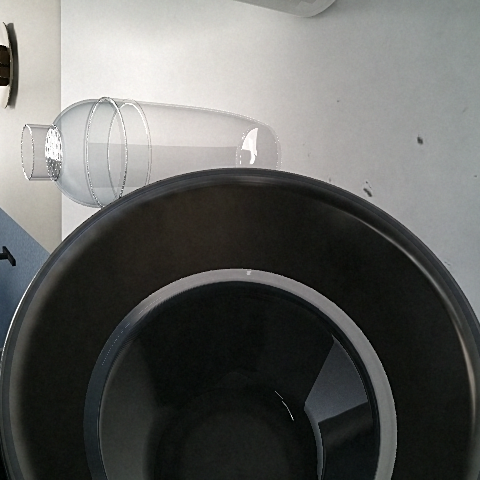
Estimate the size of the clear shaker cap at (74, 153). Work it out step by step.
True size ≈ 7.1 cm
Opposite edges: (68, 106), (81, 204)
Size in the image = sqrt((81 - 68)^2 + (204 - 106)^2) = 99 px
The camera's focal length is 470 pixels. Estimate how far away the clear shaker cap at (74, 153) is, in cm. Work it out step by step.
Depth = focal length * true size / size in the image = 470 * 7.1 / 99 = 33.7 cm
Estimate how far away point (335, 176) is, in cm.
37.4
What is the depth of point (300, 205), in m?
0.115
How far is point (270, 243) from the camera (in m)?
0.128
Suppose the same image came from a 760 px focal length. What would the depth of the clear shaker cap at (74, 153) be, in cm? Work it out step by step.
Depth = focal length * true size / size in the image = 760 * 7.1 / 99 = 54.5 cm
